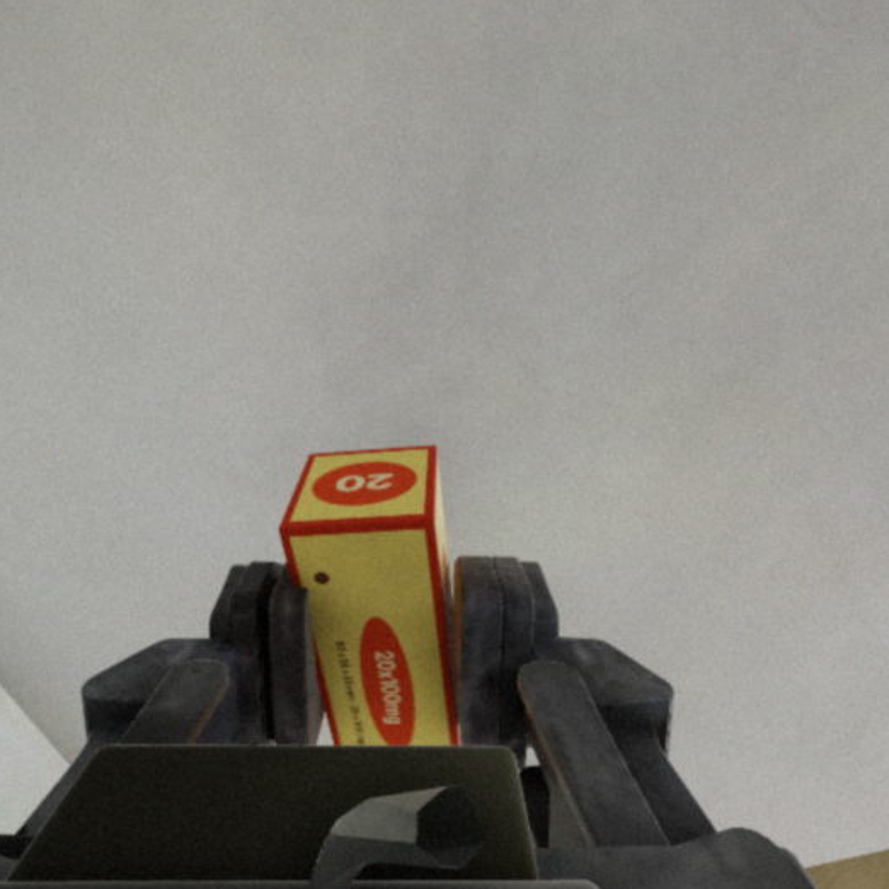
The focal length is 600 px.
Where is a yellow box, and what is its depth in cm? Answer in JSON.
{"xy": [387, 506], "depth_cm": 10.6}
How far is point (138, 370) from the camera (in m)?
0.198
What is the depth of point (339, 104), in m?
0.164
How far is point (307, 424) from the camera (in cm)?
19.6
